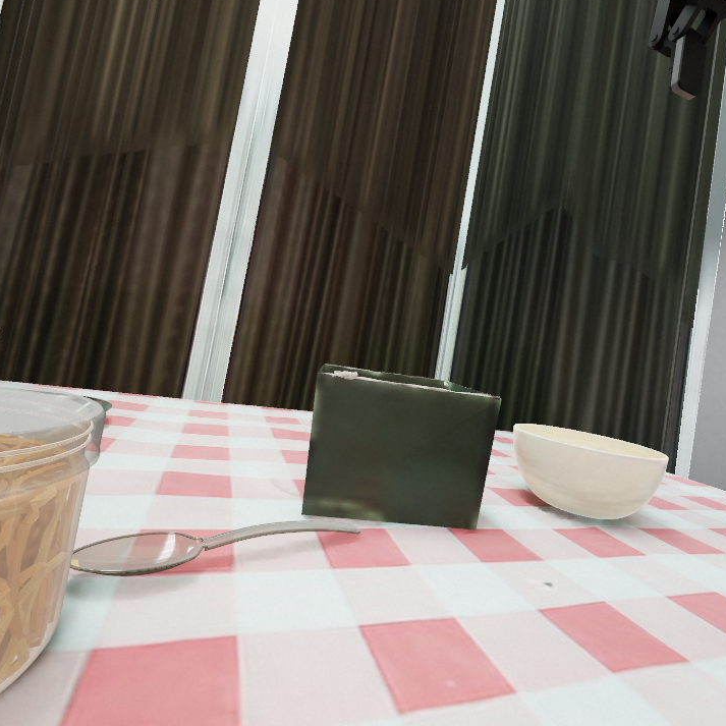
- What gripper opening do I need for the dark box seen at 404,477 in m?
- 0.108 meters
- Would you say the metal spoon seen at 142,548 or the dark box seen at 404,477 is farther from the camera?
- the dark box
- In the actual world, the metal spoon seen at 142,548 is how far from the dark box seen at 404,477 in m?
- 0.133 meters
